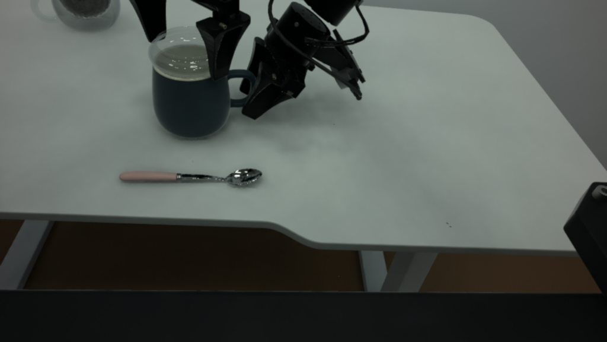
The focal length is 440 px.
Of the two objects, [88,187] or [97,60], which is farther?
[97,60]

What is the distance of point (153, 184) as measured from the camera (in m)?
0.482

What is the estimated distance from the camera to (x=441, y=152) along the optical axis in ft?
1.891

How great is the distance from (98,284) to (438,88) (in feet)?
3.367

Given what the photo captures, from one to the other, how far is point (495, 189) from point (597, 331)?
335mm

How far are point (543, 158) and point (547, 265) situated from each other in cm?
100.3

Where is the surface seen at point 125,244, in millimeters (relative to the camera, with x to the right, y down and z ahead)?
(-526, 217, 1312)

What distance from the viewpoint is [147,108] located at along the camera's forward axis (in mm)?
578

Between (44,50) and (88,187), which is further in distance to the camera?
(44,50)

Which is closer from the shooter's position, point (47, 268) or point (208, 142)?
point (208, 142)

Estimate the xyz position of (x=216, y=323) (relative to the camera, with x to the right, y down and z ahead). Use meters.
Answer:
(-0.039, 0.069, 0.200)

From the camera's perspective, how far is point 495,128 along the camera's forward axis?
62.8cm

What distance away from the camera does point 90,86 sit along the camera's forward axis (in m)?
0.601

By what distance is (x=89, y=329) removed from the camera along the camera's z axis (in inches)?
7.55

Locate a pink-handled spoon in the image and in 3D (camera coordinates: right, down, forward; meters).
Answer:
(252,174), at (-0.057, 0.004, 0.501)

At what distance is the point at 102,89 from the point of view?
0.598 m

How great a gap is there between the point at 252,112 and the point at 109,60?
10.40 inches

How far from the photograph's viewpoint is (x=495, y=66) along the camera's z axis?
765mm
